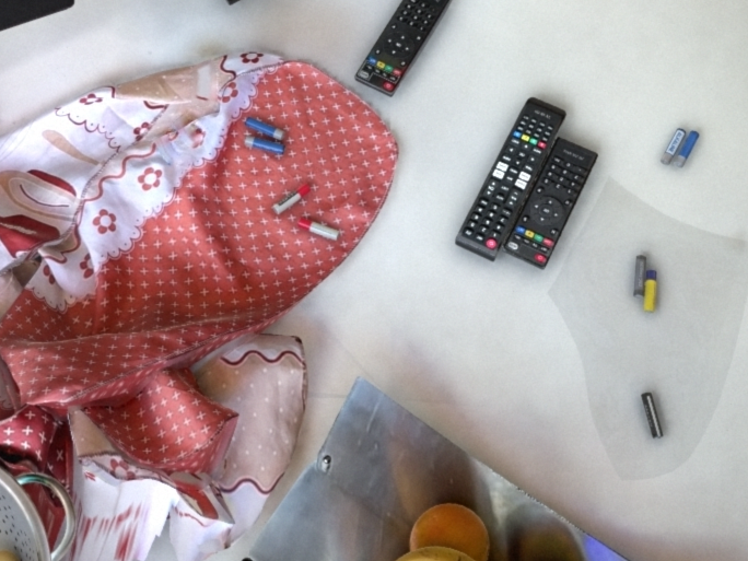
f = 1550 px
Can I get the width of the black remote at (499,188)? Use m. -> about 0.04m
Any idea how wide the clear plastic bag at (651,358) is? Use m. -> about 0.18m
